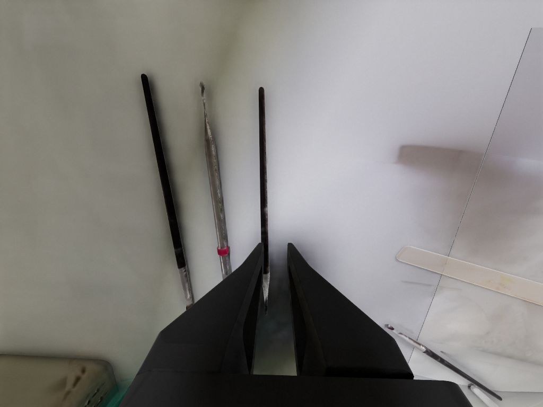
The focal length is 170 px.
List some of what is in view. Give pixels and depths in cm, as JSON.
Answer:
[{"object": "metal rod", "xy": [211, 156], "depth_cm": 10.2}, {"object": "translucent nail file", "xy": [468, 271], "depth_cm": 12.7}, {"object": "black brush", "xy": [153, 126], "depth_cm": 10.0}]

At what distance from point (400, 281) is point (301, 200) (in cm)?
10.8

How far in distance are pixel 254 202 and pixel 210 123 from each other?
0.056m

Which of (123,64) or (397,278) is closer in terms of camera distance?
(123,64)

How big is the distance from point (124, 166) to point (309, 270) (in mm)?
132

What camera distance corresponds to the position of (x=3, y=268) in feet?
0.446

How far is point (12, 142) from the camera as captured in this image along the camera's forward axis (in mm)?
107

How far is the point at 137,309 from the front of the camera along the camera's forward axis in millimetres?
147

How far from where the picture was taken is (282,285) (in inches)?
5.43

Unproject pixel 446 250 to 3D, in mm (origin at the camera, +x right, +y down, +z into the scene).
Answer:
(132, 36, 127)

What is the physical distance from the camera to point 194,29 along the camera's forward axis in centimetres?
8.9

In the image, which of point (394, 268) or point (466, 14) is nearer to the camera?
point (466, 14)

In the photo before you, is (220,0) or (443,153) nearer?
(220,0)

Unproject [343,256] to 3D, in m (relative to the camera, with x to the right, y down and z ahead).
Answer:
(0.056, 0.041, 0.129)

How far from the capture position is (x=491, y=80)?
9.5cm

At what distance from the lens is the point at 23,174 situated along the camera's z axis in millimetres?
113

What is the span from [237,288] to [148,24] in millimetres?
140

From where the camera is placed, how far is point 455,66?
9.3 cm
